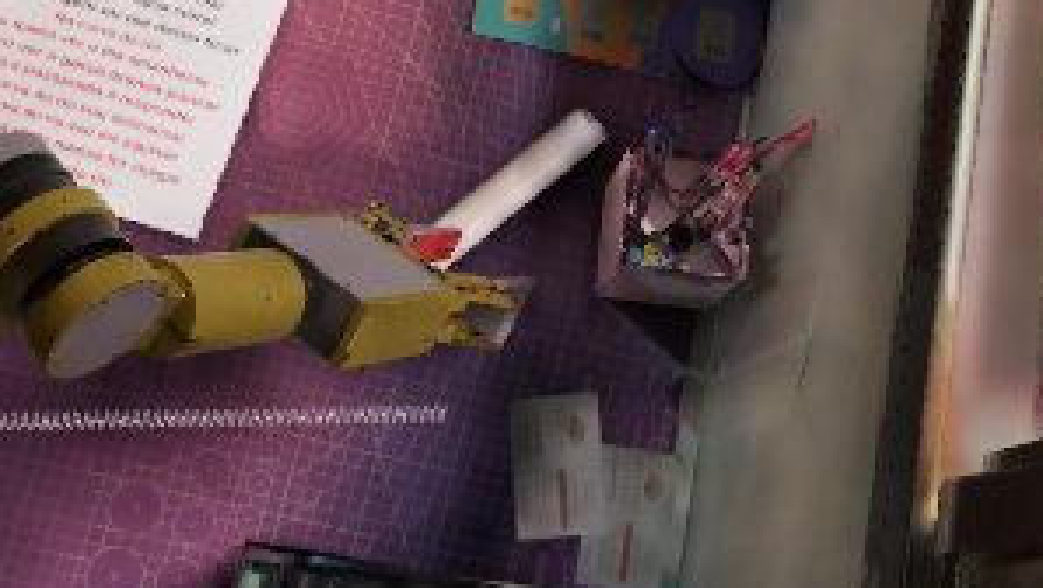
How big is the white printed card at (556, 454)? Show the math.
Real span ≈ 9.0 cm
Endpoints: (552, 395), (562, 535)
Span in pixels = √((562 - 552)² + (535 - 395)²) = 140 px
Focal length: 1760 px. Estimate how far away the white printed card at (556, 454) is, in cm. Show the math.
Depth = focal length · real span / span in pixels = 1760 · 9.0 / 140 = 113.1 cm
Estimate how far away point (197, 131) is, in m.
1.17
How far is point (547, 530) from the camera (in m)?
1.14
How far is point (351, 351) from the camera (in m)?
0.92
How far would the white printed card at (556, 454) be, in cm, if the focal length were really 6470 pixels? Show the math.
Depth = focal length · real span / span in pixels = 6470 · 9.0 / 140 = 415.9 cm
